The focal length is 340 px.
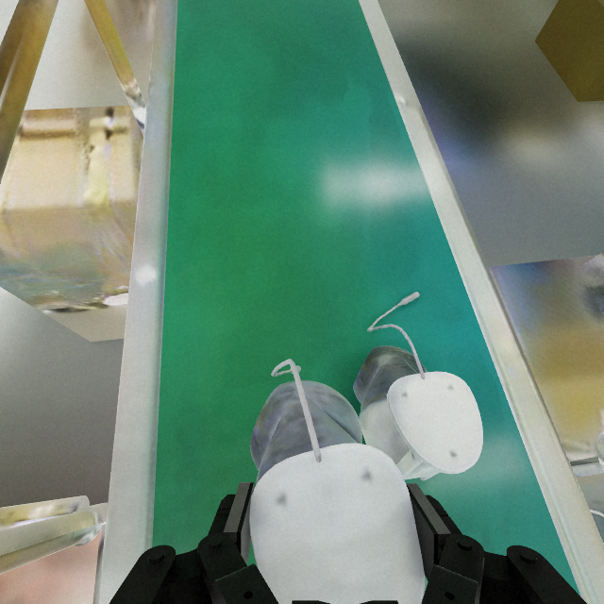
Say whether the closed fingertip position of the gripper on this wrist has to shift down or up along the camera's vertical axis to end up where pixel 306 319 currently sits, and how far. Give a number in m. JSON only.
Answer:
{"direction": "up", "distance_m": 0.073}

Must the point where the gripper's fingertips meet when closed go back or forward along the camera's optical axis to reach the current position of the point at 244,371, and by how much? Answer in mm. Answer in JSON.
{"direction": "forward", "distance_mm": 260}

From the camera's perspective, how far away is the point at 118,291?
36.59 inches

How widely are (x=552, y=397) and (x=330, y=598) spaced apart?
1.839 feet

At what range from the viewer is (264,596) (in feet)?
0.30

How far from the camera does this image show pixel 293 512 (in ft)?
0.48

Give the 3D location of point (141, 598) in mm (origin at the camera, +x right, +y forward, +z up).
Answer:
(-46, 98, -86)

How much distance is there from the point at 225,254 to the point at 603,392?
2.082 ft

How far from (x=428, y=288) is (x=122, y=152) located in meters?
0.67

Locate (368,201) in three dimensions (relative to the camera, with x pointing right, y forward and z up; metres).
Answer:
(0.108, 0.550, 0.163)

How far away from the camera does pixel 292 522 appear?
146 mm

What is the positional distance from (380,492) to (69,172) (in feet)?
2.63

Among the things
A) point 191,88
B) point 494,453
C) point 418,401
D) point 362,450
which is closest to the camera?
point 362,450

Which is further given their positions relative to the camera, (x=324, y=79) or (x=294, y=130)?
(x=324, y=79)

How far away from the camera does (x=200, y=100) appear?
0.64m

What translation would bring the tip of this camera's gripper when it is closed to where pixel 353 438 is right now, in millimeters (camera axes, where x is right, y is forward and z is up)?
(23, 70, 2)

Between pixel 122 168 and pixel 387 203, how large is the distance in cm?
53.2

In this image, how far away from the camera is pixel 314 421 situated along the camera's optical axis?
0.738 feet

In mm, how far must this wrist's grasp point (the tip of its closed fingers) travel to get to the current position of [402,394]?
139

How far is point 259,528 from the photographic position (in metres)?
0.14

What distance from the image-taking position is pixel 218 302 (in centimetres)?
46.4

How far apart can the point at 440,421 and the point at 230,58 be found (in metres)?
0.78

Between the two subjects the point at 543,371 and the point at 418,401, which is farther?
the point at 543,371

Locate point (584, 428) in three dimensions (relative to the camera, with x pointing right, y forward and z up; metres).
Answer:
(0.432, 0.518, -0.194)

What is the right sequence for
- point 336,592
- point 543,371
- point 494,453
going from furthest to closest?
1. point 543,371
2. point 494,453
3. point 336,592

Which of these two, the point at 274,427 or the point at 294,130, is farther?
the point at 294,130

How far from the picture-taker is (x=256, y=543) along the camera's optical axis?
0.14m
